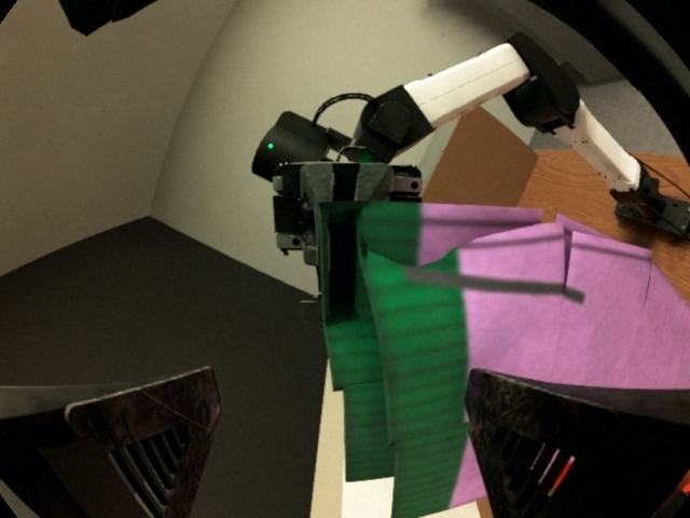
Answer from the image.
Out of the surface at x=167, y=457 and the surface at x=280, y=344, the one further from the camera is the surface at x=280, y=344.
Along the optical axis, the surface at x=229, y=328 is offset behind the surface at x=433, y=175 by 33.0 inches.
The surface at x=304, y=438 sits 47.2 inches from the camera.
